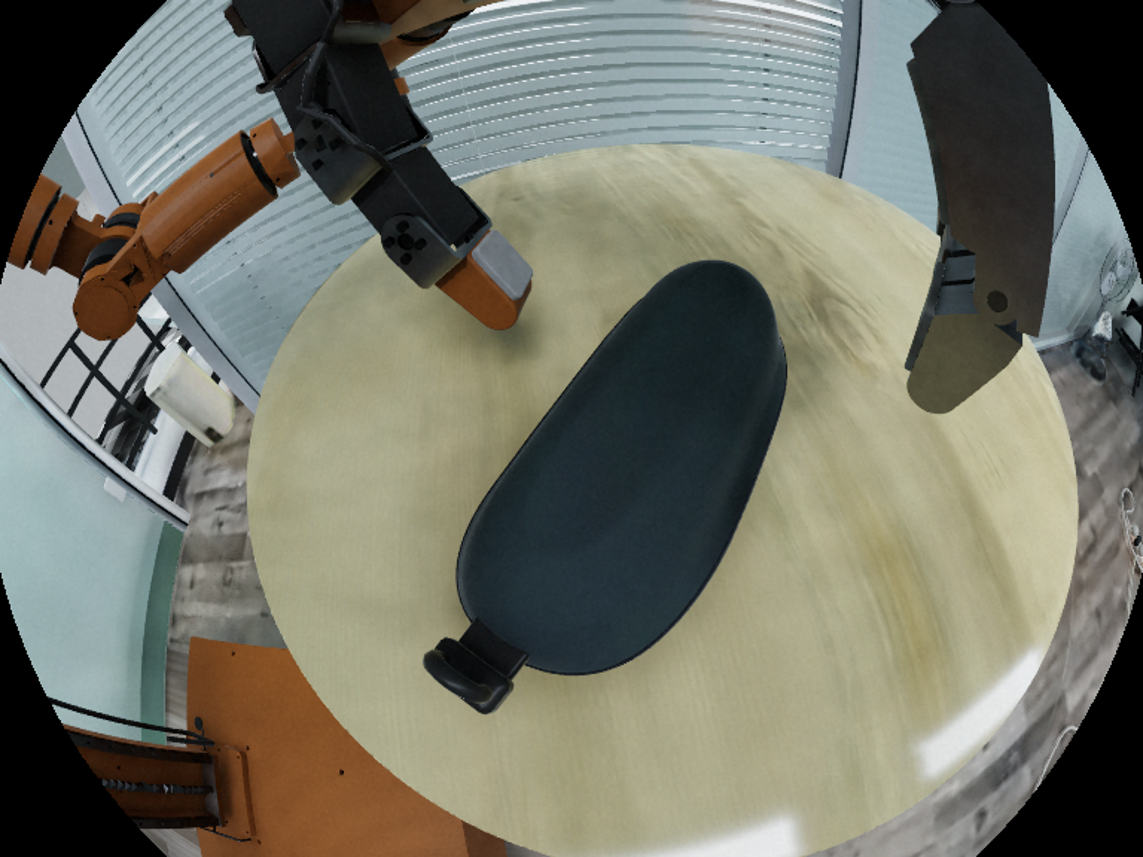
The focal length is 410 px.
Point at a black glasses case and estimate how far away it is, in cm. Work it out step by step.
Position in the image: (710, 405)
Endpoints: (531, 431), (717, 568)
Size in pixels = √((717 − 531)² + (568 − 431)²) = 231 px
Physical size ≈ 6.3 cm
Depth = focal length × physical size ÷ size in pixels = 410 × 6.3 ÷ 231 = 11.2 cm
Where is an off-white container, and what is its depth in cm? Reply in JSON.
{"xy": [210, 409], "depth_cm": 115.6}
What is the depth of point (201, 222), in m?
0.185
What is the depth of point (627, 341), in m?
0.118
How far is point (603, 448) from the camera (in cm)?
9.6
